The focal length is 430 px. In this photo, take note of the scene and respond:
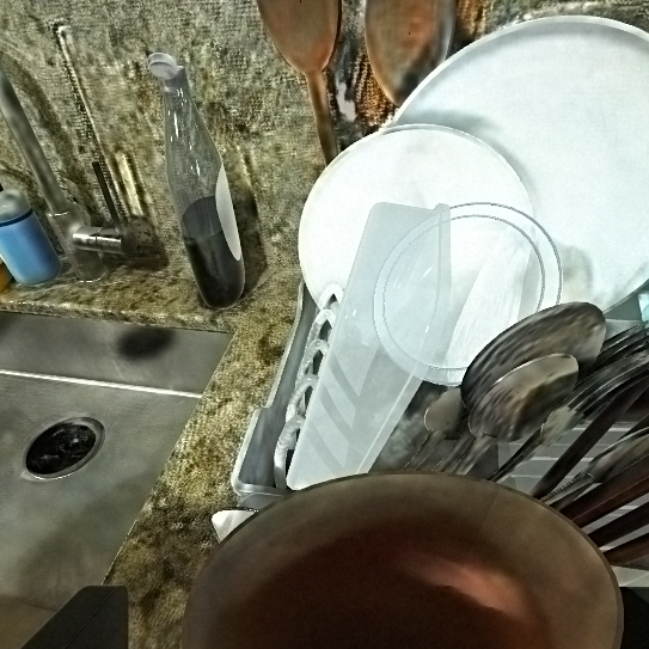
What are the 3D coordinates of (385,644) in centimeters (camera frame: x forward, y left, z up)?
(14.2, -2.1, -11.0)

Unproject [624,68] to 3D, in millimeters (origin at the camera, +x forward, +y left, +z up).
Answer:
(304, -207, 176)

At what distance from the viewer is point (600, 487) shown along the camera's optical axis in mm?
175

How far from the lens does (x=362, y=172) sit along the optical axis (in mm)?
361

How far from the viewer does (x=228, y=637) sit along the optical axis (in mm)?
65

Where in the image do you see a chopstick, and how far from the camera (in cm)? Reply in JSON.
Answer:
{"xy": [583, 441], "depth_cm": 19.7}

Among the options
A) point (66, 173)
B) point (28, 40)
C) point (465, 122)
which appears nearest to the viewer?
point (465, 122)

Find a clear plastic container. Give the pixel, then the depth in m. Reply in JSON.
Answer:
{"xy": [368, 353], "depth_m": 0.195}

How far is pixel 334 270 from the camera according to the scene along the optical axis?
1.335 feet

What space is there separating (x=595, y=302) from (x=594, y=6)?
10.07 inches

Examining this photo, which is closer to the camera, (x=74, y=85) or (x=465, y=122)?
(x=465, y=122)

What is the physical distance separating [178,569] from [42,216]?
58.1 cm

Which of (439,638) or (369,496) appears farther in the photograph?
(439,638)

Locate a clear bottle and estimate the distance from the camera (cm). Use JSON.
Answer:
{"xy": [184, 121], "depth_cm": 44.1}

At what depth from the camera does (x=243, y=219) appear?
23.20 inches

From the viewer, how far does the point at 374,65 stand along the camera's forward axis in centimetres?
37.2

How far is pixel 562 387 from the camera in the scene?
17.8cm

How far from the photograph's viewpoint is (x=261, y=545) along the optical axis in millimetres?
65

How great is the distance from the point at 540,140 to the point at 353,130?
210 millimetres

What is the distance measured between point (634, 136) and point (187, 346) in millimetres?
523
